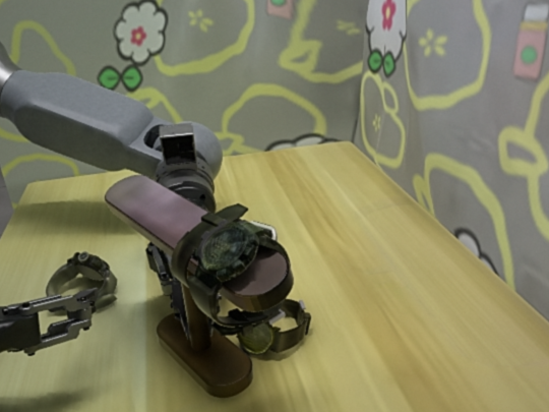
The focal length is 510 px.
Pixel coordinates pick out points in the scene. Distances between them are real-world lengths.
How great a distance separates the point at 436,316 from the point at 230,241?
27.8 centimetres

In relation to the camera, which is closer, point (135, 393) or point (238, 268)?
point (238, 268)

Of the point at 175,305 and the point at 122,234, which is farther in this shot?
the point at 122,234

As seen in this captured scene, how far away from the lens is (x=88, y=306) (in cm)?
43.7

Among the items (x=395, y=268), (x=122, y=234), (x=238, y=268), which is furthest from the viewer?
(x=122, y=234)

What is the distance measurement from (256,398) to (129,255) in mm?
302

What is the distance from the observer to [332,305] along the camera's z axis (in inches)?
21.95

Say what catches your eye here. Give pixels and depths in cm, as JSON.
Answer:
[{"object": "watch", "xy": [101, 268], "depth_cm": 59.7}]

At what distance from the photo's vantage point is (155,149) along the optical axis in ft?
2.213

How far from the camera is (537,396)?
1.420 ft

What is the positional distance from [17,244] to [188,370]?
381mm

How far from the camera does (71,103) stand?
2.176 feet

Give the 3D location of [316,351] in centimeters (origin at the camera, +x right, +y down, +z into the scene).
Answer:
(4.1, 14.1, 49.7)

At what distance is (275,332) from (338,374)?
7.0cm

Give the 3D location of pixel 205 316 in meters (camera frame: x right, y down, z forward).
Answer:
(-0.063, 0.102, 0.474)

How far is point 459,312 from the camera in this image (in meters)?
0.535

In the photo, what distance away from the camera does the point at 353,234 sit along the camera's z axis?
2.266 ft

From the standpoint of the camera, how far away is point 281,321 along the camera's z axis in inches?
21.21
